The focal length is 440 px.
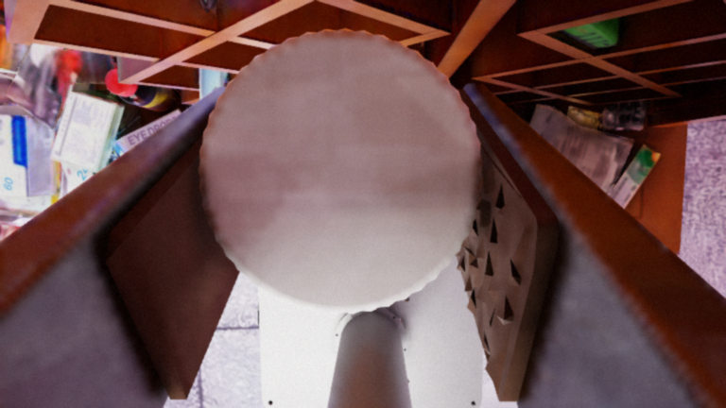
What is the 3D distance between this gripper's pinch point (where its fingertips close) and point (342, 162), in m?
0.033

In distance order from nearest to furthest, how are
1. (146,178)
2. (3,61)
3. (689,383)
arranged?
(689,383), (146,178), (3,61)

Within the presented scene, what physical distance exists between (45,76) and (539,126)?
0.615 metres

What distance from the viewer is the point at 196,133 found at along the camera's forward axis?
0.063 metres

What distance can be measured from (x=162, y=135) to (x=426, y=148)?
35 mm

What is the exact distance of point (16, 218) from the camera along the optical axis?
57.3cm

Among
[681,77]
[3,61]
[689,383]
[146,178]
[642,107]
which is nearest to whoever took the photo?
[689,383]

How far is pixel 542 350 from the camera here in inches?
1.72

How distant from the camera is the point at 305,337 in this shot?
1.126 m

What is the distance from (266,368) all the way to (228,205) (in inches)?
46.76

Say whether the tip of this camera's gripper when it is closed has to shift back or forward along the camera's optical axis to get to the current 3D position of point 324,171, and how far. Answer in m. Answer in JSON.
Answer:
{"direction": "back", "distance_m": 0.033}

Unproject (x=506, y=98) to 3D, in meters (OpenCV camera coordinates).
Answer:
(0.184, -0.135, 0.559)

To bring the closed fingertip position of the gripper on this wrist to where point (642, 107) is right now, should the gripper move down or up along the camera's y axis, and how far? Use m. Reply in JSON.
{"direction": "up", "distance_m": 0.118}

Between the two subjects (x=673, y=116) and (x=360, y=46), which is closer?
(x=360, y=46)

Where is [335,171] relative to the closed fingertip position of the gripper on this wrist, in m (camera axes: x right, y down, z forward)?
(-0.001, 0.006, -0.033)

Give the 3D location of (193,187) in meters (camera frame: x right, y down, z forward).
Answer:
(-0.021, -0.002, 0.055)

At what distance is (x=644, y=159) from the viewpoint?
22.44 inches

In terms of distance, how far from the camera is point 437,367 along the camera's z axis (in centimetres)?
112.5

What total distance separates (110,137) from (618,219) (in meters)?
0.587

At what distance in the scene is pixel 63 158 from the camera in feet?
1.693

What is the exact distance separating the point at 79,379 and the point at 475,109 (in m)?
0.061

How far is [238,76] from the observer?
0.054m

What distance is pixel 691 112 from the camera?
1.645 ft

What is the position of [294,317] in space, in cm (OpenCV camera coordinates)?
(-17.7, 29.4, 112.2)

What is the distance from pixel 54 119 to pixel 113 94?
0.236 feet

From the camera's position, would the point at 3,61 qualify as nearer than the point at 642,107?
Yes
